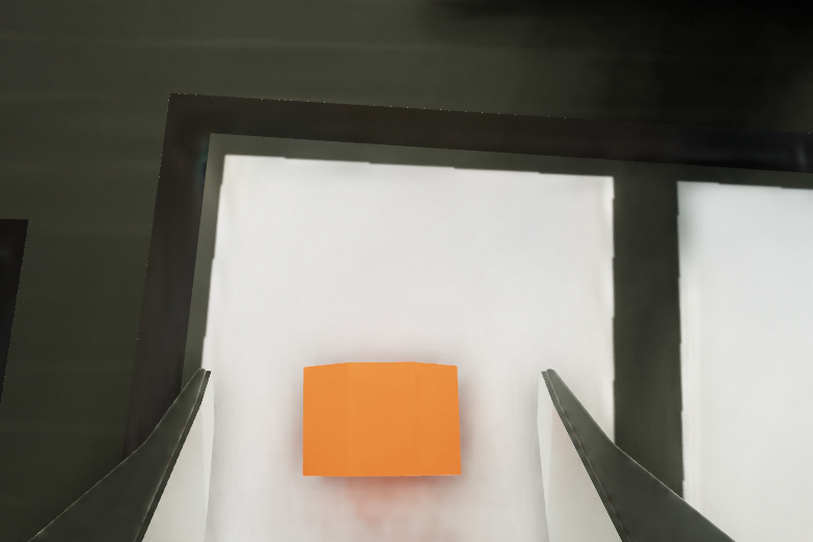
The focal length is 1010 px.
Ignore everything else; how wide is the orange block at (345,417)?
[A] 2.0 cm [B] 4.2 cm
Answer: A
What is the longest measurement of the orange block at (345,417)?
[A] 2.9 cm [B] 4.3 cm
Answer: A
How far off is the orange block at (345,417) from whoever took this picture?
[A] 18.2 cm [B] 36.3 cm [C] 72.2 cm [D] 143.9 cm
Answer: A
